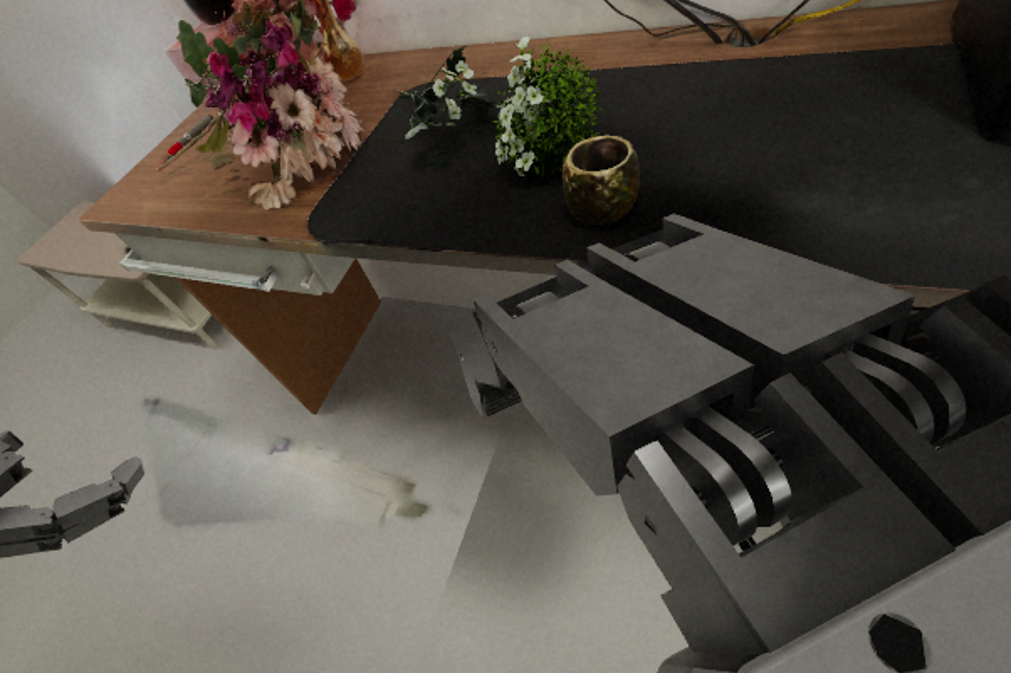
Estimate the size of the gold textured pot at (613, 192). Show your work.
Real size ~ 8.8 cm
Edges: (601, 135), (601, 224)
Apparent size = 224 - 135 = 89 px
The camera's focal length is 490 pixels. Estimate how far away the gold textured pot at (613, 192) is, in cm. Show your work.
Distance = focal length * real size / apparent size = 490 * 8.8 / 89 = 48.4 cm
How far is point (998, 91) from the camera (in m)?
0.445
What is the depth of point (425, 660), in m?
1.000
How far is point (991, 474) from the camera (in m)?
0.058
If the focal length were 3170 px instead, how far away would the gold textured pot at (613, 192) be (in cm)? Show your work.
Distance = focal length * real size / apparent size = 3170 * 8.8 / 89 = 313.4 cm
